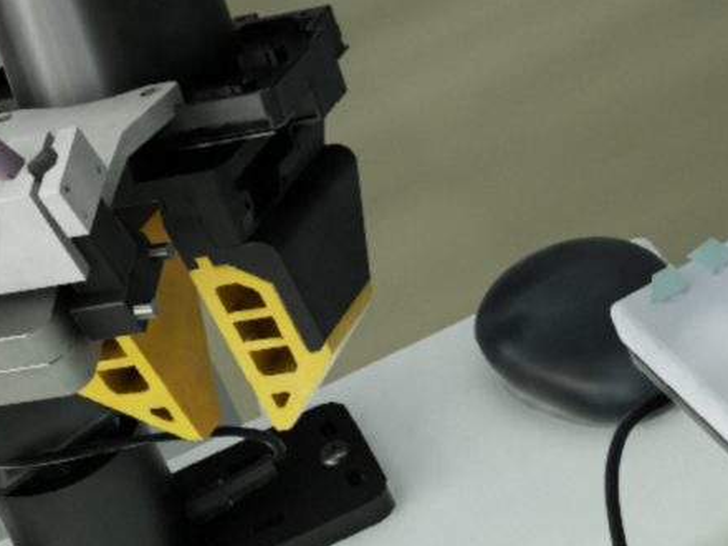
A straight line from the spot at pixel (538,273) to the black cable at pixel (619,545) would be twenty-six centimetres long.
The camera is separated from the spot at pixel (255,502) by one hundred thirteen centimetres.
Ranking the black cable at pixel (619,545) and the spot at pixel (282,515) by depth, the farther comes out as the spot at pixel (282,515).
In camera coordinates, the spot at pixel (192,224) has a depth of seventy-four centimetres.
